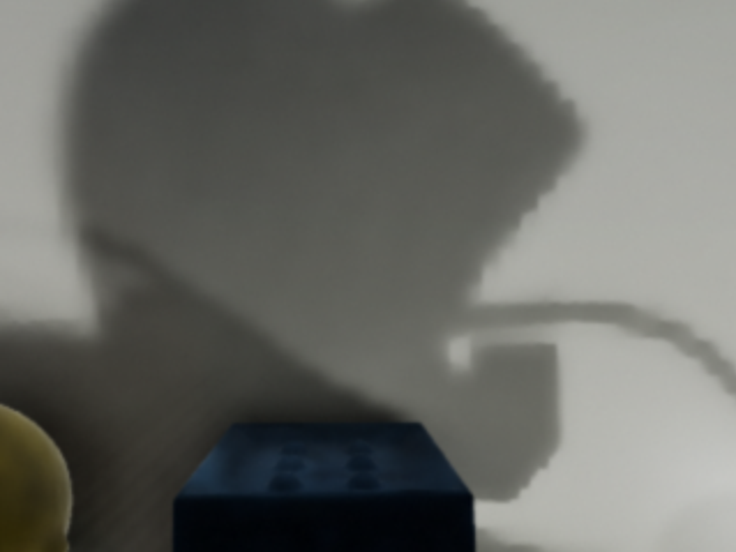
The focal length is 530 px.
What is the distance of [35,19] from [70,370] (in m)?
0.104

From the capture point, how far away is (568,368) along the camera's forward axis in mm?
157

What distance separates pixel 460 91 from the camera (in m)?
0.157

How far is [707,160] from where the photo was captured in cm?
16.3

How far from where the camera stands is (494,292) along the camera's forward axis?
156mm

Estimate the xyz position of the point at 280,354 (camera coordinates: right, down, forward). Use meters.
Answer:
(-0.027, 0.021, 0.150)

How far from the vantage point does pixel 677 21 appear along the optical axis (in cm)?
16.3

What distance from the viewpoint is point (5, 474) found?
10.8 cm

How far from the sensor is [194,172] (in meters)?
0.149

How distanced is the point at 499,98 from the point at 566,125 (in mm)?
21

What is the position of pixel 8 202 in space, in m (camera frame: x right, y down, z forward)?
(-0.106, -0.022, 0.144)

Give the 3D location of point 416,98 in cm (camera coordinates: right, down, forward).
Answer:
(1.2, -5.3, 15.6)

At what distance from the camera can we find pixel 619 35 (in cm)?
16.1

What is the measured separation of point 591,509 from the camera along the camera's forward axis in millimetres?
157
